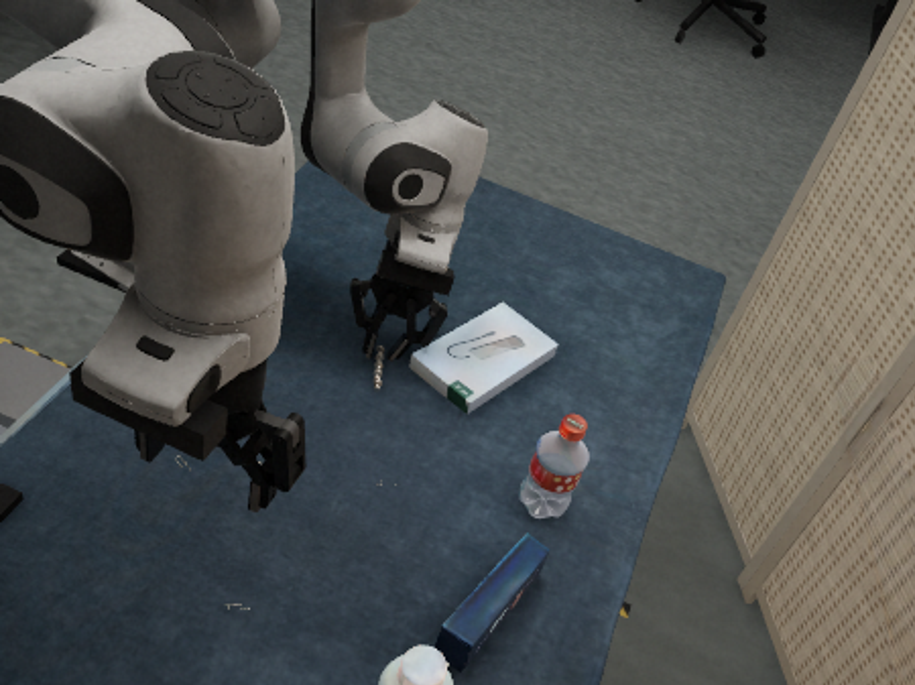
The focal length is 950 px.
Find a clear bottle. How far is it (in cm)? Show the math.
Position in the image: (566, 458)
Edges: (529, 467), (575, 486)
Size in the image = √((575 − 529)² + (486 − 467)²) = 50 px
Physical size ≈ 5.8 cm
Distance from the camera = focal length × physical size / size in the image = 950 × 5.8 / 50 = 110.2 cm
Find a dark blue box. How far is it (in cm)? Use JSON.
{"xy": [501, 588], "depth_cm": 101.5}
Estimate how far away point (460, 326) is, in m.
1.370
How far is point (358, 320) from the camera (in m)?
1.238
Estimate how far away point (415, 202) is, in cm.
108.6
